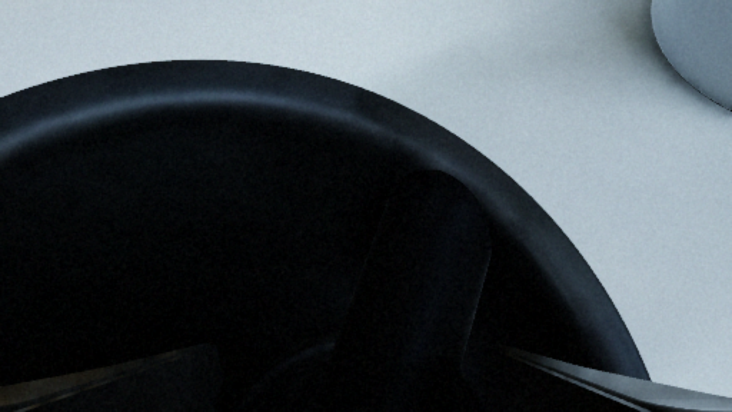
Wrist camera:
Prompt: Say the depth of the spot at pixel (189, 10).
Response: Roughly 36.5 centimetres

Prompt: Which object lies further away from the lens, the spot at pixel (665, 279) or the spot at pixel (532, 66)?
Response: The spot at pixel (532, 66)

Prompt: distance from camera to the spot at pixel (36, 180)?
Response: Roughly 11.7 centimetres

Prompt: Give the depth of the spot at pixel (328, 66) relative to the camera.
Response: Roughly 32.3 centimetres

